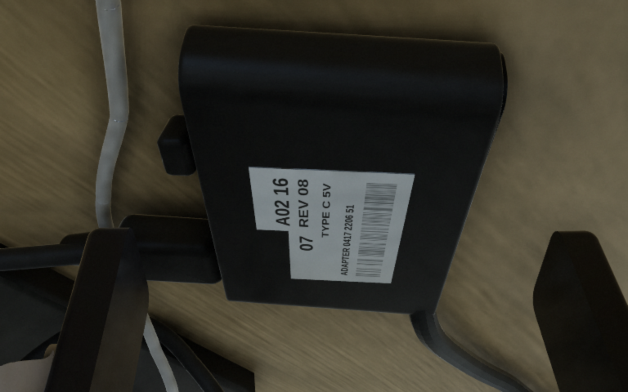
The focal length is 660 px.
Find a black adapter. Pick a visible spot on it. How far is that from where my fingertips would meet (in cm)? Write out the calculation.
Where the fingertips would meet: pixel (342, 227), depth ≈ 13.4 cm
Black adapter: pixel (295, 115), depth ≈ 11.0 cm
Forward = object depth - fingertip depth = 11.0 - 13.4 = -2.4 cm
Right of the fingertips ≈ -0.9 cm
Down from the fingertips ≈ -2.0 cm
Total distance = √(forward² + right² + down²) = √((-2.4)² + (-0.9)² + (-2.0)²) = 3.3 cm
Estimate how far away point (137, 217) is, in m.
0.160
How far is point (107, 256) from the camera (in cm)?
11.4
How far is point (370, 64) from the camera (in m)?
0.107
